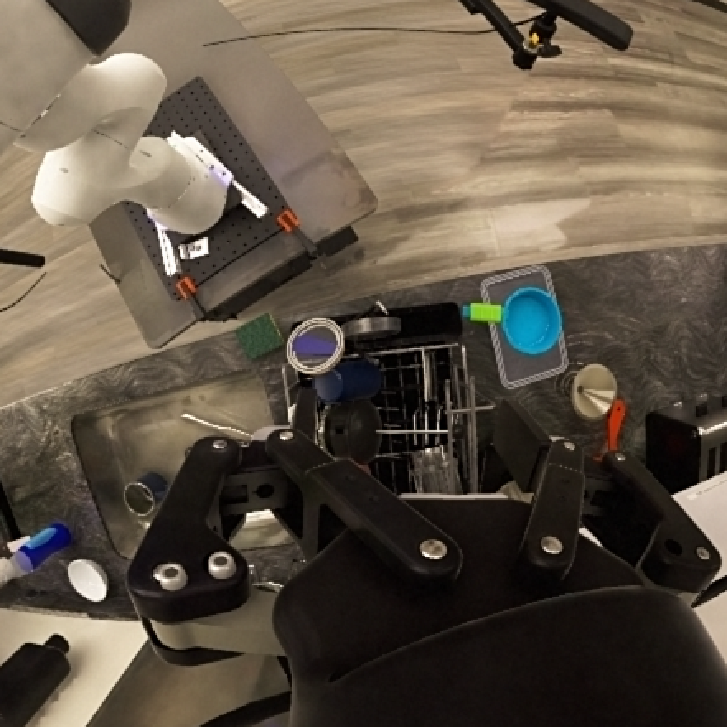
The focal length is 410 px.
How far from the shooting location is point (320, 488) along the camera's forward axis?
0.292ft

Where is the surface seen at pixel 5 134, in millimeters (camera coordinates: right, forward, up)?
(-198, 147, 142)

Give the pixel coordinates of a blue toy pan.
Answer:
(533, 322)

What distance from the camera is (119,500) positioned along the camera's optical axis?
918 mm

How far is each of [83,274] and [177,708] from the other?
1.87 meters

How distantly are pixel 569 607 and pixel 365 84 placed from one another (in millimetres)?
1908

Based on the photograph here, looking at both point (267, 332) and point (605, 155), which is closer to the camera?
point (267, 332)

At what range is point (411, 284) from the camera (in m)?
1.57

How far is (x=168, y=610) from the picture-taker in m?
0.06

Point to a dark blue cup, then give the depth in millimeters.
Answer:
(353, 378), 624 millimeters

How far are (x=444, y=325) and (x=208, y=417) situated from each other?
599mm

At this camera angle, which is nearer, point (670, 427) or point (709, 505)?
point (709, 505)

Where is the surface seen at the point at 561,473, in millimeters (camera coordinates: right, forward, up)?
(53, 97, -28)

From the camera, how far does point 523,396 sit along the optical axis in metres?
0.79

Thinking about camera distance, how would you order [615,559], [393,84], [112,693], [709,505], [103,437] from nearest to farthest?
1. [615,559]
2. [709,505]
3. [112,693]
4. [103,437]
5. [393,84]

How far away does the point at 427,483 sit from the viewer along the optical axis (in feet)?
2.00

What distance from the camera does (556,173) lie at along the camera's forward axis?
1520 mm

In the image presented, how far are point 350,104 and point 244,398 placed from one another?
132.6 centimetres

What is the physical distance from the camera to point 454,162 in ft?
5.00
